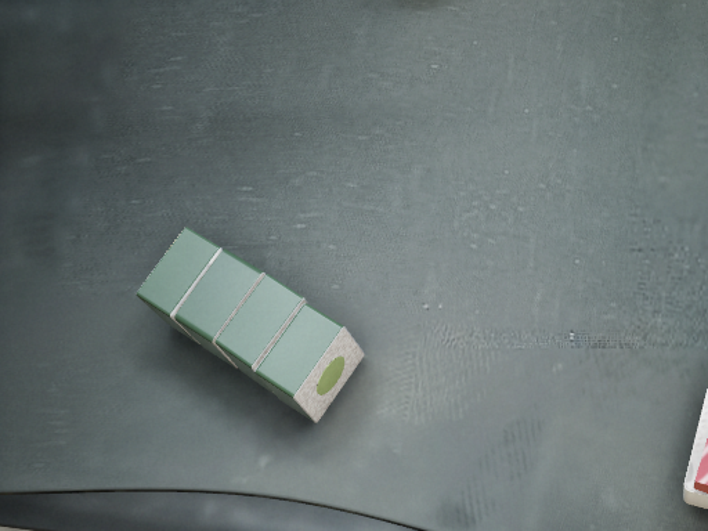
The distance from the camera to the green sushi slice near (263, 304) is 50 centimetres.
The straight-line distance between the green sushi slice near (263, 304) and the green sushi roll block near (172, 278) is 4 centimetres.
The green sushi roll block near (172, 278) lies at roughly 51 centimetres from the camera.
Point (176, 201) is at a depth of 57 centimetres.
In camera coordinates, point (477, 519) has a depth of 48 centimetres.
